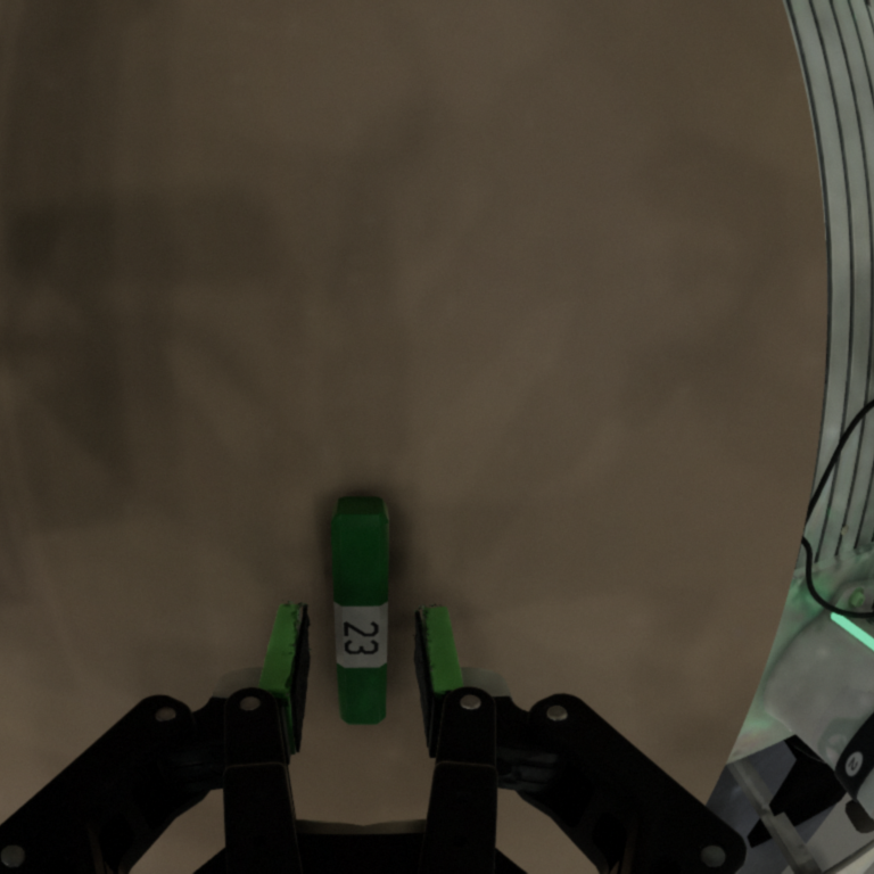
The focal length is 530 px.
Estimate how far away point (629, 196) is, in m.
0.133
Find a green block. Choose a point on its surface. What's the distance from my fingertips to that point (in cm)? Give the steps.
Where the fingertips would meet: at (362, 634), depth ≈ 15.1 cm
Green block: at (367, 601), depth ≈ 14.8 cm
Ahead = object depth - fingertip depth = 14.8 - 15.1 = -0.3 cm
Right of the fingertips ≈ 0.2 cm
Down from the fingertips ≈ -1.2 cm
Straight-line distance = √(ahead² + right² + down²) = √((-0.3)² + 0.2² + (-1.2)²) = 1.3 cm
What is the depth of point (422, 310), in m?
0.142
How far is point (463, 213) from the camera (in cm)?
13.4
